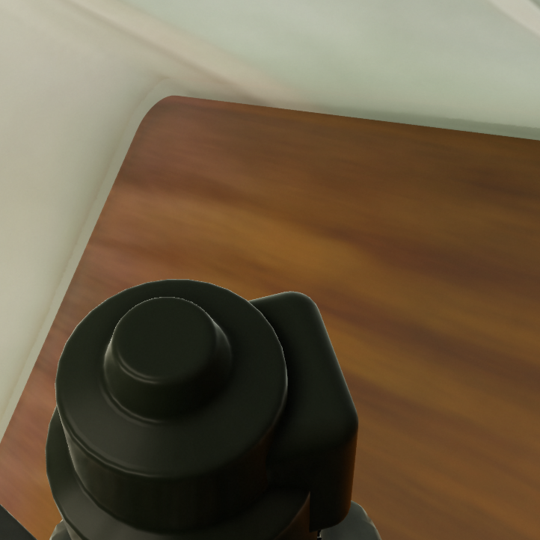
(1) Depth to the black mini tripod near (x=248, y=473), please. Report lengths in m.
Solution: About 0.065 metres
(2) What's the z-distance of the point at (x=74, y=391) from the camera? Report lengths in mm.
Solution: About 65 millimetres
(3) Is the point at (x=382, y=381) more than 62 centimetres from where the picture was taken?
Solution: No
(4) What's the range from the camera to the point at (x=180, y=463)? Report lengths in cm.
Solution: About 6.2 centimetres
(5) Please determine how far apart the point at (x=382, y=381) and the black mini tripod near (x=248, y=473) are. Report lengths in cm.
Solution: About 33.7 centimetres
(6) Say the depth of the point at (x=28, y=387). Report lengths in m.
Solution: About 0.567 metres
